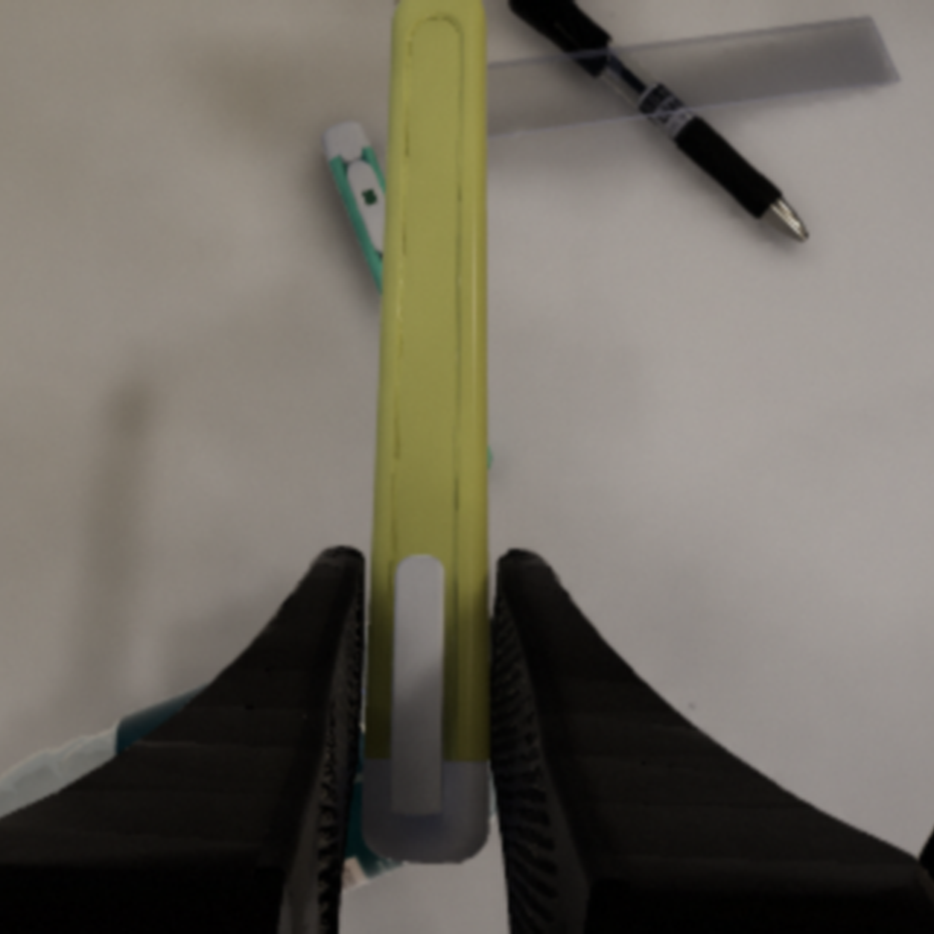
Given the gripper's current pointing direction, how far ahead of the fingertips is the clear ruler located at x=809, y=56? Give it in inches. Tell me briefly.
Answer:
Close to 9.7 inches.
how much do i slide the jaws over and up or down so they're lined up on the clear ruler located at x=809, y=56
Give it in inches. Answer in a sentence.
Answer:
The offset is 5.2 inches right and 2.4 inches up.
